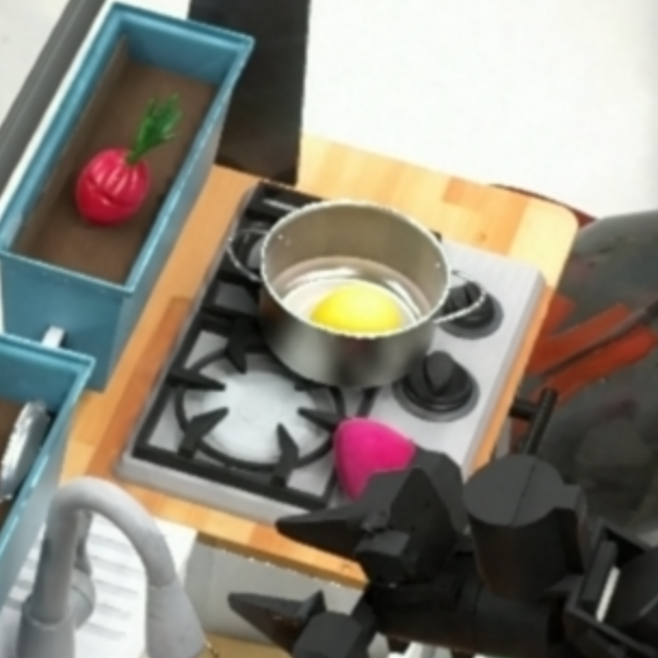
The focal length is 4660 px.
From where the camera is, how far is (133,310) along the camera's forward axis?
3.094m

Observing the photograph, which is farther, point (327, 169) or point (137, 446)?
point (327, 169)

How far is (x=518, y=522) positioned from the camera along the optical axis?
2.600 metres

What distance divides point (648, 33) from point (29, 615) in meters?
1.574

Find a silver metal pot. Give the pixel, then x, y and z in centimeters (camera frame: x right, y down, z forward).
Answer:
(295, 278), at (-2.3, -3.5, 320.8)

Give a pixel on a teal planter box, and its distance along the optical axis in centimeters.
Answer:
[109,332], 304.7 centimeters

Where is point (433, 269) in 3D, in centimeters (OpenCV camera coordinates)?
(7.2, -4.1, 317.6)

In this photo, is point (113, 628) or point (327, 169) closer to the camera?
point (113, 628)

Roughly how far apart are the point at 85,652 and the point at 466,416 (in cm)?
33.3

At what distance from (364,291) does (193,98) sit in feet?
0.611

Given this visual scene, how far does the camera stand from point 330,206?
318.2cm

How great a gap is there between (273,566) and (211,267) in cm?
25.8

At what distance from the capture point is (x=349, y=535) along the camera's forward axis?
9.069ft

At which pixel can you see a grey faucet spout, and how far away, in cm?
(53, 576), 288.9 cm

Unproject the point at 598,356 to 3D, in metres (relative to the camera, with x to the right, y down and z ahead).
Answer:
(0.221, 0.022, 3.819)

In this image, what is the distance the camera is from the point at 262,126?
129.74 inches

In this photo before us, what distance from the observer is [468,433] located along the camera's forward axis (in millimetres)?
3156

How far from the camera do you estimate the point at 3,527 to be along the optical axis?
114.40 inches

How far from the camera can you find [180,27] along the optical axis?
319.0 centimetres
